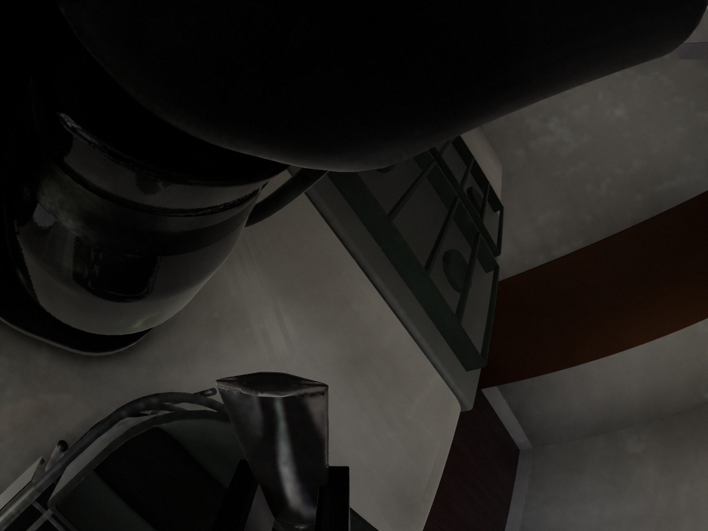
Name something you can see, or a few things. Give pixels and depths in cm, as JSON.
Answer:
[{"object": "silver fork", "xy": [275, 406], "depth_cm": 5.2}]

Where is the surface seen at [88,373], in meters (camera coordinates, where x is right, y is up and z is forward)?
(-0.179, -0.073, 0.173)

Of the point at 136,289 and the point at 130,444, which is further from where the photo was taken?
the point at 130,444

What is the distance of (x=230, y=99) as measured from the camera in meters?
0.040

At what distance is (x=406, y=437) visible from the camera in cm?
37.5

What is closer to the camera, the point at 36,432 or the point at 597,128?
the point at 36,432

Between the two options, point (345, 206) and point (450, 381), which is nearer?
point (345, 206)

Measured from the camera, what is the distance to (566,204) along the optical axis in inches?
60.98

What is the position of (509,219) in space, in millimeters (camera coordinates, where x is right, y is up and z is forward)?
(860, 255, 1738)

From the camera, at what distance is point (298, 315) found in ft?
1.083

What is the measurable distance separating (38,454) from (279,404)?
0.222m

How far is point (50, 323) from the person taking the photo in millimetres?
147

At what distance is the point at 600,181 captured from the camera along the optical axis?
1398 millimetres

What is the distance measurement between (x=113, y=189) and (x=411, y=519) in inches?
17.00

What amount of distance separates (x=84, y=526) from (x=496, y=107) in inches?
5.47

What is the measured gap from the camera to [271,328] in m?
0.301

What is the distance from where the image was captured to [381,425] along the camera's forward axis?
353mm

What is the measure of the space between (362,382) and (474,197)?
653mm
